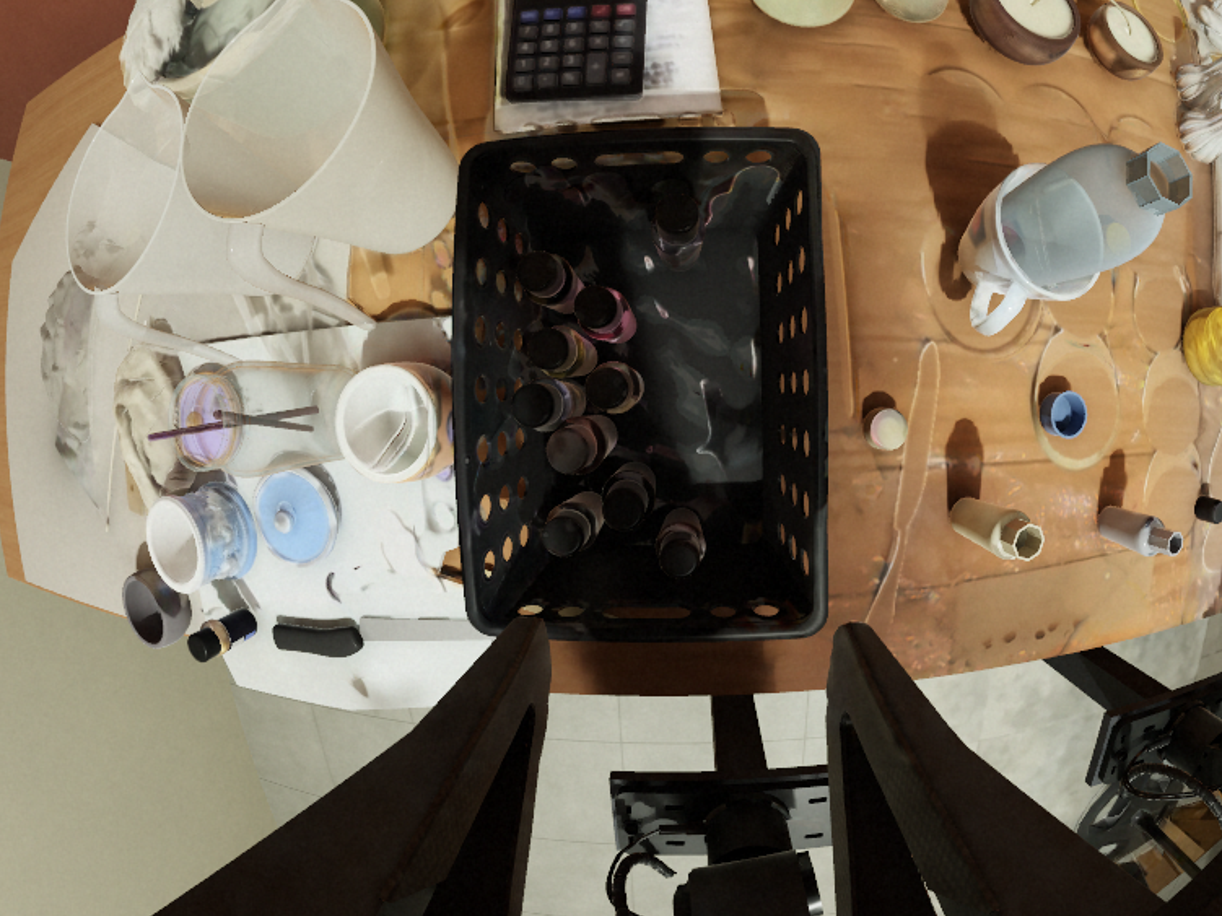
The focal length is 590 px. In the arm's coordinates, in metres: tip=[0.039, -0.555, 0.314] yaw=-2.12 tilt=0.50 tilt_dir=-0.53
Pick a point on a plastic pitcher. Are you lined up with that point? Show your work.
Plastic pitcher: pixel (290, 117)
Going straight down, the gripper lands at: (690, 458)
Offset right in the image ≈ -0.258 m
Offset up in the image ≈ 0.208 m
Image right, in the arm's axes = (cos(yaw), sin(yaw)) = (cos(-2.12), sin(-2.12)) = (-0.522, -0.853)
Image up, in the arm's axes = (-sin(yaw), cos(yaw)) = (0.853, -0.522)
Move = offset right · image right + offset up · image up = -0.258 · (-0.522, -0.853) + 0.208 · (0.853, -0.522) = (0.312, 0.111) m
Target = tip + move = (0.039, -0.555) + (0.312, 0.111) = (0.351, -0.444) m
Length of the move = √(0.312² + 0.111²) = 0.331 m
Lined up (within 0.02 m)? 0.331 ≥ 0.02, so no
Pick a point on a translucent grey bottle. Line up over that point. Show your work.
Translucent grey bottle: pixel (1120, 194)
Going straight down, the gripper lands at: (690, 458)
Offset right in the image ≈ 0.181 m
Offset up in the image ≈ 0.138 m
Image right, in the arm's axes = (cos(yaw), sin(yaw)) = (cos(-2.12), sin(-2.12)) = (-0.522, -0.853)
Image up, in the arm's axes = (-sin(yaw), cos(yaw)) = (0.853, -0.522)
Move = offset right · image right + offset up · image up = 0.181 · (-0.522, -0.853) + 0.138 · (0.853, -0.522) = (0.023, -0.226) m
Target = tip + move = (0.039, -0.555) + (0.023, -0.226) = (0.062, -0.781) m
Length of the move = √(0.023² + (-0.226)²) = 0.227 m
Already lined up (within 0.02 m)? 0.227 ≥ 0.02, so no
